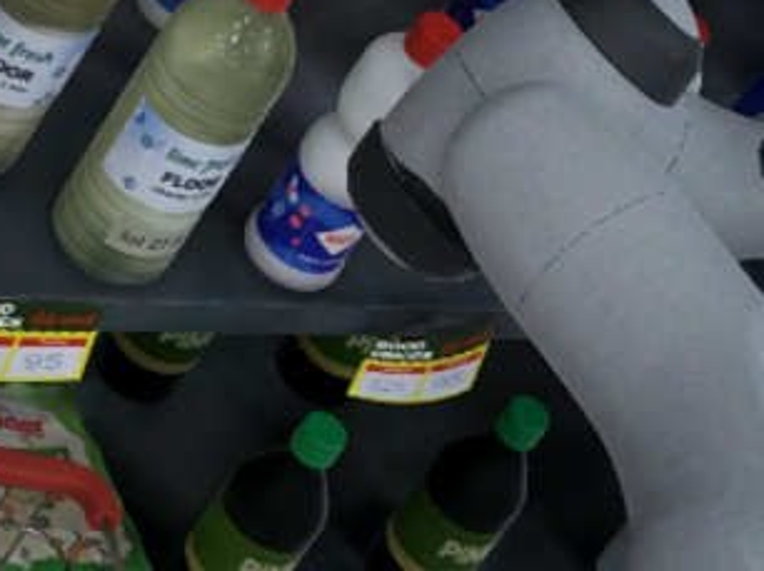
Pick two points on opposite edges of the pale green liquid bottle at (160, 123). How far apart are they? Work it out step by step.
Real size ≈ 7.9 cm
Edges: (120, 98), (232, 169)
Size in the image = sqrt((232 - 120)^2 + (169 - 98)^2) = 133 px
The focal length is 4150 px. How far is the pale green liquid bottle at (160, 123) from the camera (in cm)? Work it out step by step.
Distance = focal length * real size / size in the image = 4150 * 7.9 / 133 = 246.5 cm
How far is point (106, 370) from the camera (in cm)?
303.5
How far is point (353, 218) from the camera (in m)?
2.562
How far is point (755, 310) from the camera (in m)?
2.128
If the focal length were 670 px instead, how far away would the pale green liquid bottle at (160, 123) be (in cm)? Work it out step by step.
Distance = focal length * real size / size in the image = 670 * 7.9 / 133 = 39.8 cm
